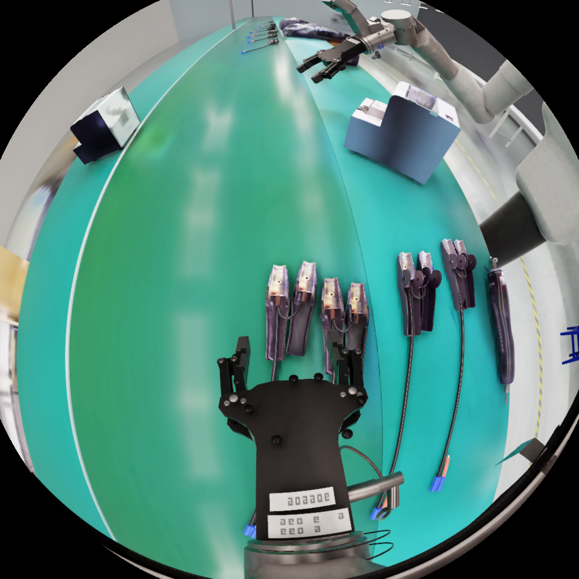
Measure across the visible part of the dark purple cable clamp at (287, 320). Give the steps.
Actual span ≈ 5.1 cm
Edges: (266, 319), (310, 322)
Span in pixels = sqrt((310 - 266)^2 + (322 - 319)^2) = 44 px
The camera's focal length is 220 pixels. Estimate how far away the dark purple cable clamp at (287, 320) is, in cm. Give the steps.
Distance = focal length * actual span / span in pixels = 220 * 5.1 / 44 = 25.5 cm
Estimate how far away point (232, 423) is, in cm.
12.1
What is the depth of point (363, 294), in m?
0.261
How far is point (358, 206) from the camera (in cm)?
31.8
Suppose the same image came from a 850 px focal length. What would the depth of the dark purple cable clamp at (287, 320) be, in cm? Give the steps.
Distance = focal length * actual span / span in pixels = 850 * 5.1 / 44 = 98.5 cm
